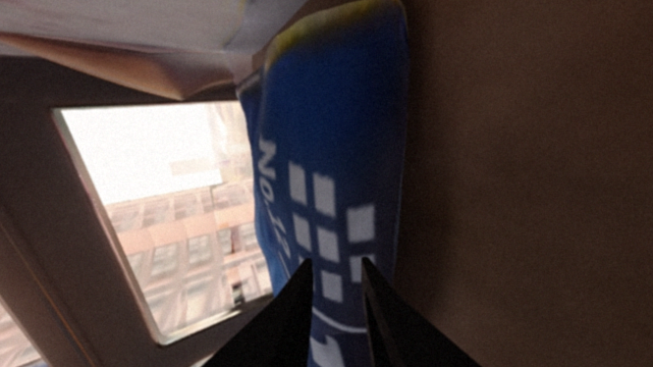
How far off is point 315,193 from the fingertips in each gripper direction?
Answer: Left: 0.011 m, then up: 0.029 m, then forward: 0.021 m.
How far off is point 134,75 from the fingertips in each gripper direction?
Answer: Left: 0.221 m, then up: 0.086 m, then forward: 0.195 m.
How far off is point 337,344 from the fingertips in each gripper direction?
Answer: Right: 0.001 m, then down: 0.085 m, then forward: 0.012 m.
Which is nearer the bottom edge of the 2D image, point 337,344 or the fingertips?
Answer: Point 337,344.
